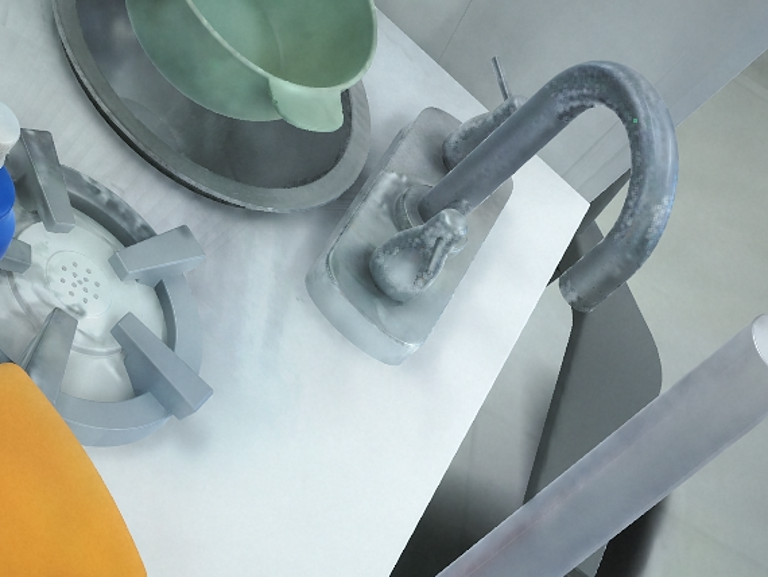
Input: Along the viewing direction, how far away is the tap knob at <392, 262>, in feet?
Output: 4.7 ft.
Input: Does the tap knob at <392, 262> measure wider than 0.17 ft across? Answer yes or no.
Output: No.
